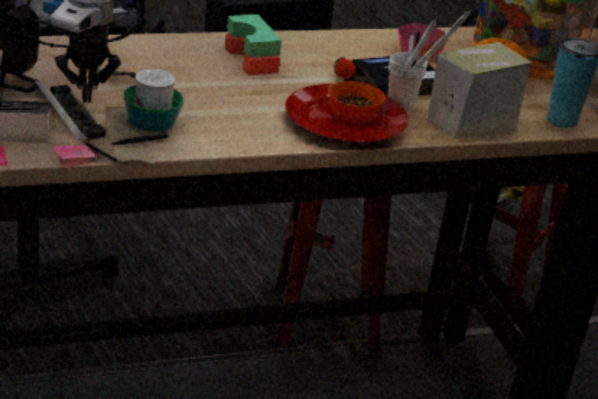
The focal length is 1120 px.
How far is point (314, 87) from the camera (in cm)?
241.6
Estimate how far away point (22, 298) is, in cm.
336.4
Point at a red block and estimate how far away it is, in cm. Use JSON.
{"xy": [252, 67], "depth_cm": 248.4}
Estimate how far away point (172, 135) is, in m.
2.222
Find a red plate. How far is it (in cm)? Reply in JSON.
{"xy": [308, 107], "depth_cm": 236.7}
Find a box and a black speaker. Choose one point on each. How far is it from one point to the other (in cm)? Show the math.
Box: at (480, 77), depth ≈ 225.2 cm
Black speaker: at (13, 64), depth ≈ 229.0 cm
Offset across the image ≈ 95.1 cm
Depth offset = 229.0 - 225.2 = 3.8 cm
Straight-line distance = √(offset across the image² + depth offset²) = √(95.1² + 3.8²) = 95.2 cm
